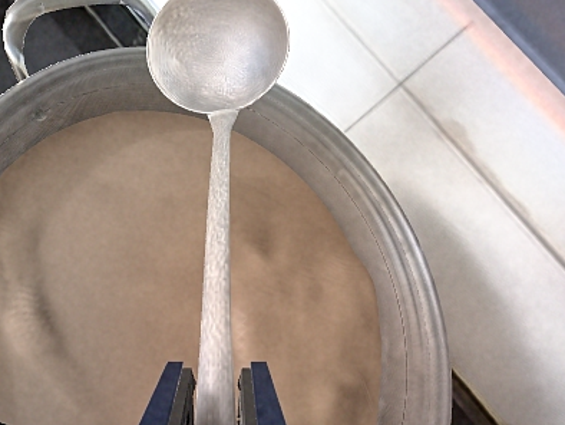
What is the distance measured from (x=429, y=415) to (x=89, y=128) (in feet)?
0.780

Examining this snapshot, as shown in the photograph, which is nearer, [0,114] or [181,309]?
[0,114]

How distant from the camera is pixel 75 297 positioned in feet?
0.664

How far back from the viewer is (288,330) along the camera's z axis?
25.0 centimetres

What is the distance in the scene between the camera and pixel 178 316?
22.6 cm

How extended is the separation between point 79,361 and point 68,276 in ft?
0.127

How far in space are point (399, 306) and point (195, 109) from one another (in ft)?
0.589

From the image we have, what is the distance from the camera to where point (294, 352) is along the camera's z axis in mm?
246

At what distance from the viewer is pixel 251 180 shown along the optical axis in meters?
0.295

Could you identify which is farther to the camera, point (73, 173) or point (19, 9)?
point (73, 173)

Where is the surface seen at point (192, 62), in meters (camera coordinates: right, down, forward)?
(-0.043, -0.071, 0.202)

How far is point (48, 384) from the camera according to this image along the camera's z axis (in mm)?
181

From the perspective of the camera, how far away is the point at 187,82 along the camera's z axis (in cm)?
19.9

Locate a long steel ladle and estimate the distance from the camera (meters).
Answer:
(208, 66), 0.204 meters

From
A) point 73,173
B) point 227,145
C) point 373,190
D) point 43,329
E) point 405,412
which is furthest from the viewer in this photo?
point 373,190

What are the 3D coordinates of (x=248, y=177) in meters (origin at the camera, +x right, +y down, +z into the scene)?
(-0.023, -0.024, 0.295)

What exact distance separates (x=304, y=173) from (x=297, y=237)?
0.050 meters

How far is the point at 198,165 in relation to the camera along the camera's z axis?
0.276 m
